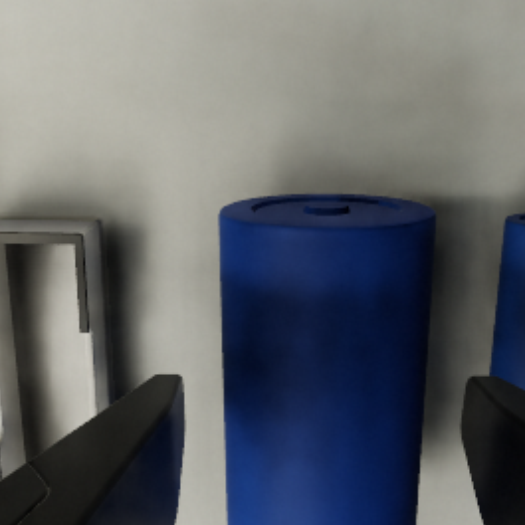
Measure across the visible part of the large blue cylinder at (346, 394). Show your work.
Actual span ≈ 3.1 cm
Edges: (224, 394), (425, 394)
Span in pixels = 425 − 224 = 201 px
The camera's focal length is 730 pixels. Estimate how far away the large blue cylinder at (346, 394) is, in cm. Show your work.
Depth = focal length × actual span / span in pixels = 730 × 3.1 / 201 = 11.3 cm
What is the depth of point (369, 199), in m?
0.119
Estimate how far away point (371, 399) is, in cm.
10.4
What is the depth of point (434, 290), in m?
0.132
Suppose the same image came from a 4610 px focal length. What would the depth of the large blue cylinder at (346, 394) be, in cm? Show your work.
Depth = focal length × actual span / span in pixels = 4610 × 3.1 / 201 = 71.1 cm
